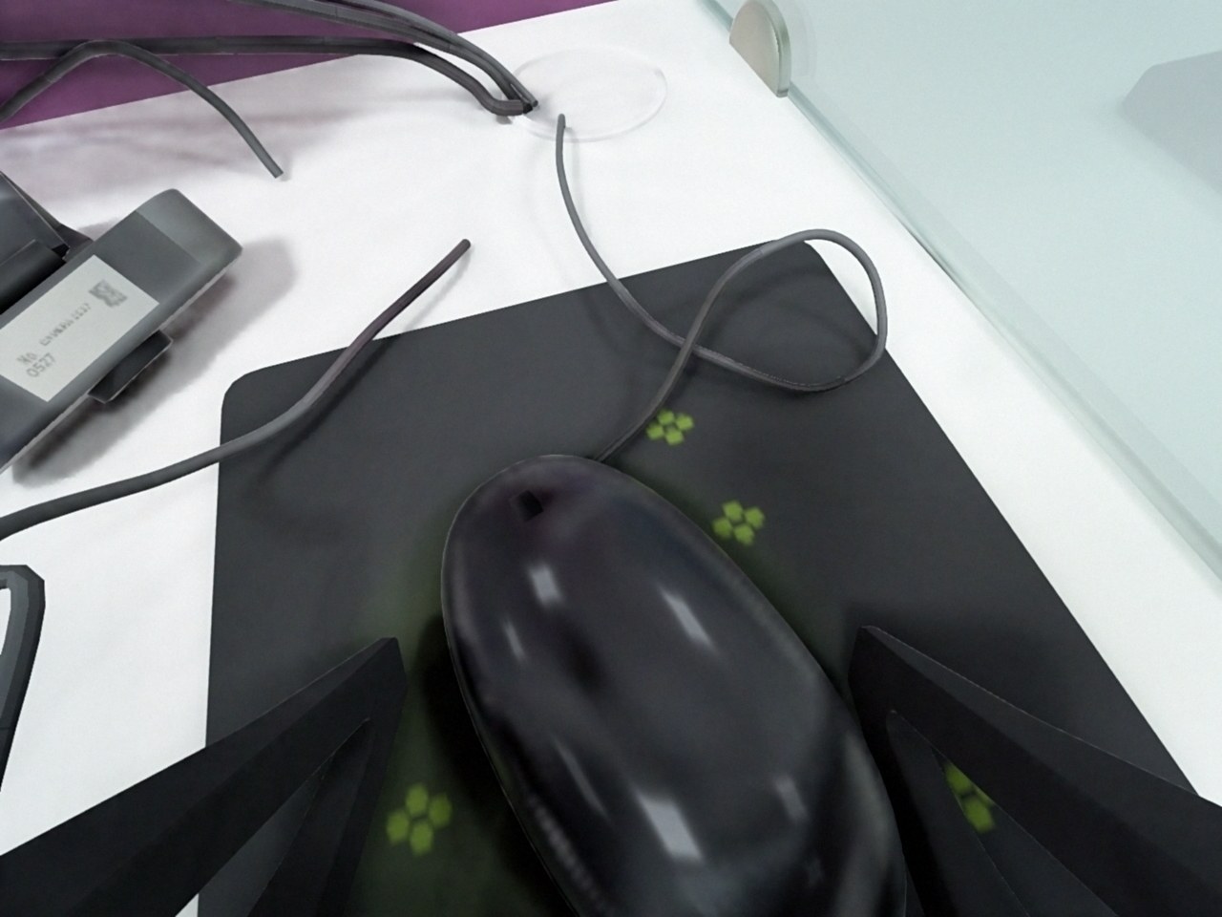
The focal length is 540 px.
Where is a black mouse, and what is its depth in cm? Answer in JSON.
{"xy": [684, 785], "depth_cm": 7.5}
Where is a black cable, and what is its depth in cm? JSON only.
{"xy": [97, 47], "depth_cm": 18.0}
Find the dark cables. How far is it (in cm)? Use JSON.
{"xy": [167, 42], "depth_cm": 19.0}
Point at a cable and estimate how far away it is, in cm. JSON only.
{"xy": [750, 259], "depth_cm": 13.3}
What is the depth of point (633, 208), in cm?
18.7
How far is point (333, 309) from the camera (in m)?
0.171
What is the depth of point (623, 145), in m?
0.204
